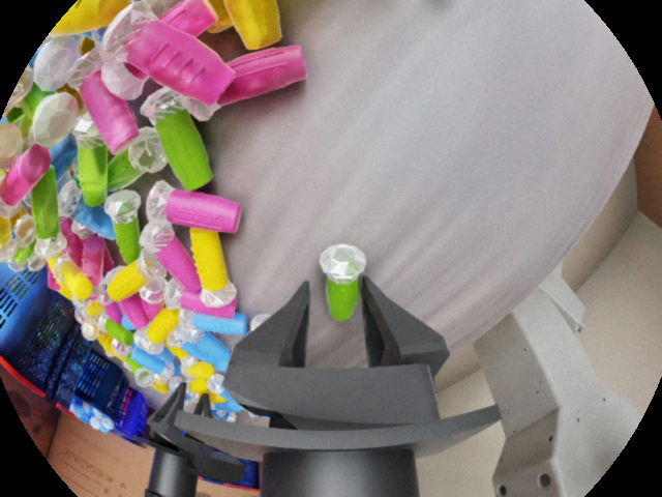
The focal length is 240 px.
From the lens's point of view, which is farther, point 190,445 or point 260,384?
point 190,445

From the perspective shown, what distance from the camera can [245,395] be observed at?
6.5 cm

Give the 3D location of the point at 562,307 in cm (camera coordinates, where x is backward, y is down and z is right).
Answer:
(-44.3, 16.0, 63.4)

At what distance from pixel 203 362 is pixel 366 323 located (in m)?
0.18

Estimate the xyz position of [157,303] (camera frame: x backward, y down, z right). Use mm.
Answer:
(-157, 44, -138)

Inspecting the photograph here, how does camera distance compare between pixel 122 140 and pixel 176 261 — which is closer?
pixel 122 140

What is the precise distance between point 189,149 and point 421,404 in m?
0.14

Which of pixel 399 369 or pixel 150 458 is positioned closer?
pixel 399 369

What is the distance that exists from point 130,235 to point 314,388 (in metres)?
0.15

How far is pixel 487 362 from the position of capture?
447 mm

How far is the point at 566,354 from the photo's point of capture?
28.0 centimetres

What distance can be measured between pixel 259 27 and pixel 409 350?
0.13m

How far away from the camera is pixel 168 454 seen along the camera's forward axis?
6.10 inches

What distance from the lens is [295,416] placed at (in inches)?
2.41

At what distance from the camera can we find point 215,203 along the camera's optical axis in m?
0.12

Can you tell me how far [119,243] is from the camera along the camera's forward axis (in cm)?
12.2

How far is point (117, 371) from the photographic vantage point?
286mm
